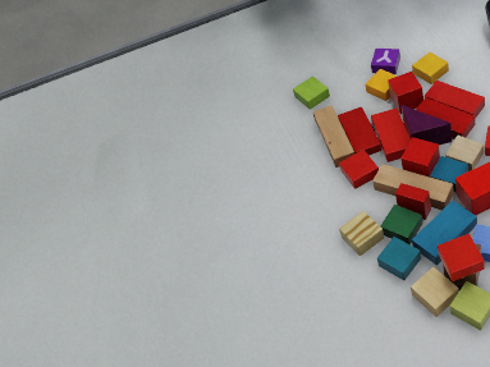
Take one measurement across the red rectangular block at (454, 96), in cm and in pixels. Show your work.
True span ≈ 6.1 cm
Edge pixels: (431, 86), (482, 108)
Span in the image = √((482 - 431)² + (108 - 86)²) = 56 px
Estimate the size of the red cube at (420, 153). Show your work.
True span ≈ 3.4 cm
Edge pixels: (415, 173), (425, 140)
Span in the image = √((425 - 415)² + (173 - 140)²) = 34 px
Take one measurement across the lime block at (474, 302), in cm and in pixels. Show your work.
True span ≈ 3.1 cm
Edge pixels: (464, 321), (482, 289)
Span in the image = √((482 - 464)² + (321 - 289)²) = 37 px
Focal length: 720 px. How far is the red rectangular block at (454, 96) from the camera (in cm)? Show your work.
Depth = focal length · true span / span in the image = 720 · 6.1 / 56 = 78.4 cm
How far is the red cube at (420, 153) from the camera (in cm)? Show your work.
Depth = focal length · true span / span in the image = 720 · 3.4 / 34 = 72.0 cm
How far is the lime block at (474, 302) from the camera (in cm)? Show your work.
Depth = focal length · true span / span in the image = 720 · 3.1 / 37 = 60.3 cm
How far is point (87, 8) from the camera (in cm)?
235.9
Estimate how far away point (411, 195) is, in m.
0.67
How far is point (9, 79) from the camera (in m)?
2.15
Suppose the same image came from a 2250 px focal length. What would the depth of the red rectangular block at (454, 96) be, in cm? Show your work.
Depth = focal length · true span / span in the image = 2250 · 6.1 / 56 = 245.1 cm
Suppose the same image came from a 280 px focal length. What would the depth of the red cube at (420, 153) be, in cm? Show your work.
Depth = focal length · true span / span in the image = 280 · 3.4 / 34 = 28.0 cm
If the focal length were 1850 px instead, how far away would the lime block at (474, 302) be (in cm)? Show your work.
Depth = focal length · true span / span in the image = 1850 · 3.1 / 37 = 155.0 cm
